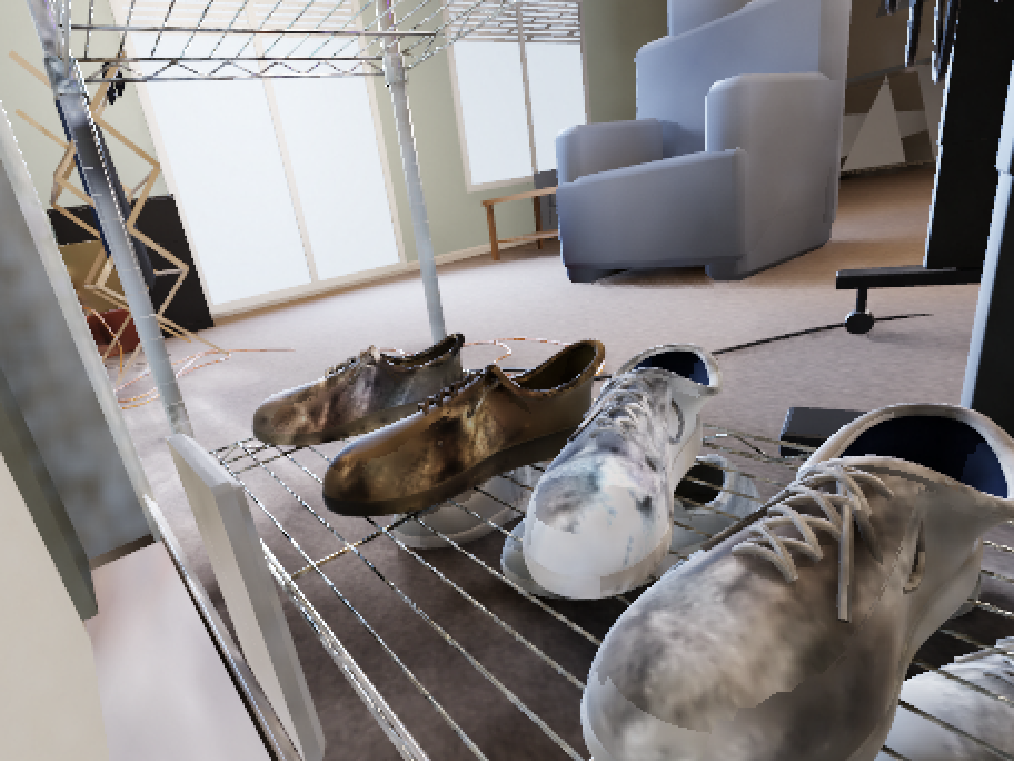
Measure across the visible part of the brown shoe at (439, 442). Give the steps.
Physical size ≈ 25.2 cm
Endpoints: (322, 489), (593, 382)
Size in pixels = √((593 − 322)² + (489 − 382)²) = 291 px
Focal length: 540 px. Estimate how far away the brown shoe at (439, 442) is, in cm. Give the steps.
Depth = focal length × physical size ÷ size in pixels = 540 × 25.2 ÷ 291 = 46.8 cm
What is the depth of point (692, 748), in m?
0.19
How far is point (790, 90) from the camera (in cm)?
175.4
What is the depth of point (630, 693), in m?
0.21
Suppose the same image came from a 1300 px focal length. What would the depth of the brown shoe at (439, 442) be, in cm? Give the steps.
Depth = focal length × physical size ÷ size in pixels = 1300 × 25.2 ÷ 291 = 112.6 cm
